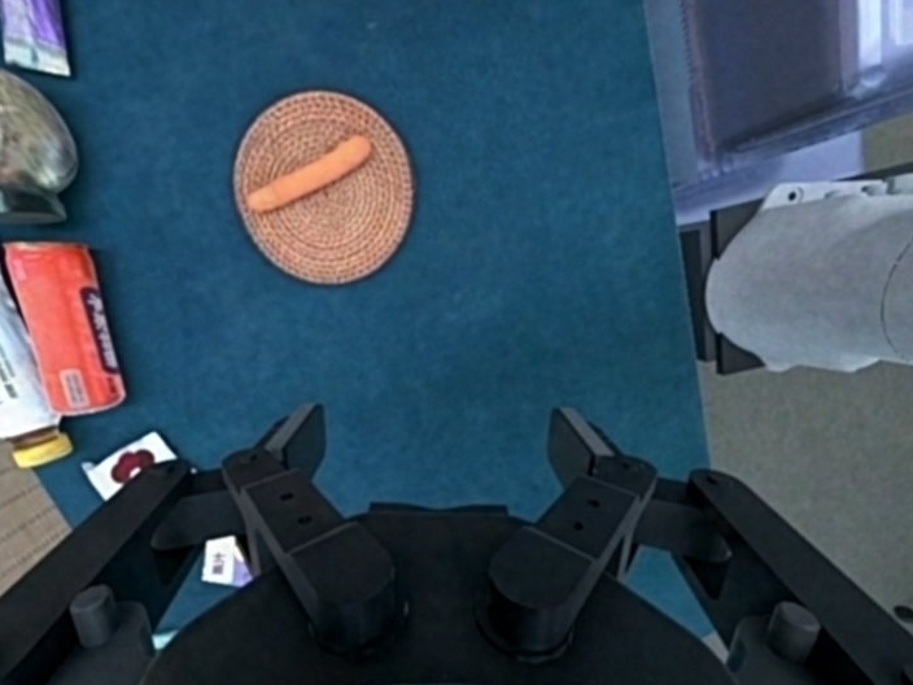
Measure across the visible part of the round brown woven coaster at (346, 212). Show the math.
True span ≈ 16.3 cm
Edge pixels: (240, 145), (407, 229)
Apparent span = sqrt((407 - 240)^2 + (229 - 145)^2) = 187 px
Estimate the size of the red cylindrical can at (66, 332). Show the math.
True span ≈ 14.7 cm
Edge pixels: (44, 242), (87, 412)
Apparent span = sqrt((87 - 44)^2 + (412 - 242)^2) = 175 px
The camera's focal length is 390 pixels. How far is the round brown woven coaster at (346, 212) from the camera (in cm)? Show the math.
Depth = focal length * true span / apparent span = 390 * 16.3 / 187 = 34.0 cm
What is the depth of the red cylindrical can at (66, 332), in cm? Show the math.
Depth = focal length * true span / apparent span = 390 * 14.7 / 175 = 32.8 cm
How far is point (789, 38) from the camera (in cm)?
37.2
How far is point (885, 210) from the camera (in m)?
0.285
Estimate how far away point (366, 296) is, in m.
0.385
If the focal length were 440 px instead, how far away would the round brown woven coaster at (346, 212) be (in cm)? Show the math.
Depth = focal length * true span / apparent span = 440 * 16.3 / 187 = 38.4 cm
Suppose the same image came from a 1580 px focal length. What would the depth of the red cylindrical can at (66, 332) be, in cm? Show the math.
Depth = focal length * true span / apparent span = 1580 * 14.7 / 175 = 132.7 cm
